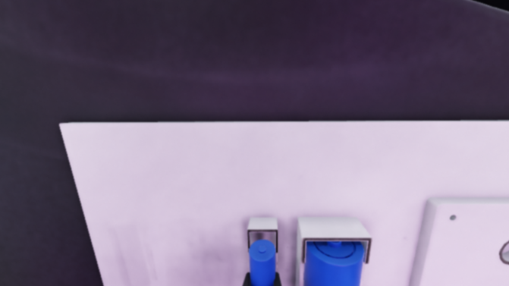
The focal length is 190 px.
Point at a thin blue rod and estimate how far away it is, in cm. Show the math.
Pixel: (260, 252)
Opposite edges: (251, 281), (273, 281)
Size in the image = 273 - 251 = 22 px
Actual size ≈ 1.2 cm
Depth = focal length * actual size / size in the image = 190 * 1.2 / 22 = 10.4 cm
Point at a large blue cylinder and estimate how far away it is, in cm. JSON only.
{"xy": [322, 262], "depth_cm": 9.8}
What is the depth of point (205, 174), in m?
0.118
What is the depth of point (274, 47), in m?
0.108
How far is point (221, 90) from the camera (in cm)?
11.3
